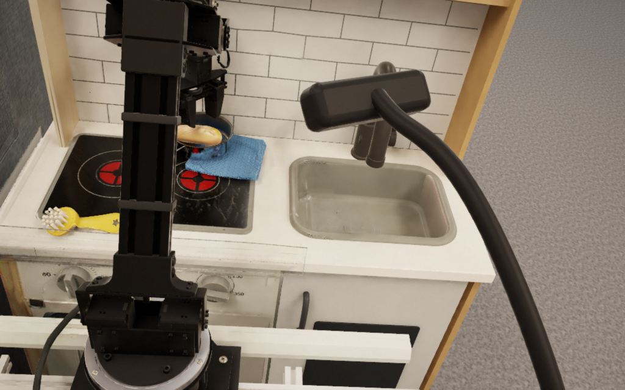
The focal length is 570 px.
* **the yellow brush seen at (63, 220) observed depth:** 71.6 centimetres
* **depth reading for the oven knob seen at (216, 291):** 76.2 centimetres
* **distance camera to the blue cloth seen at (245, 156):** 88.5 centimetres
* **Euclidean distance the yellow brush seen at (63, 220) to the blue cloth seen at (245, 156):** 28.3 centimetres
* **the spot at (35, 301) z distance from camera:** 77.8 centimetres
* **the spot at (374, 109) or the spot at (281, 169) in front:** the spot at (374, 109)
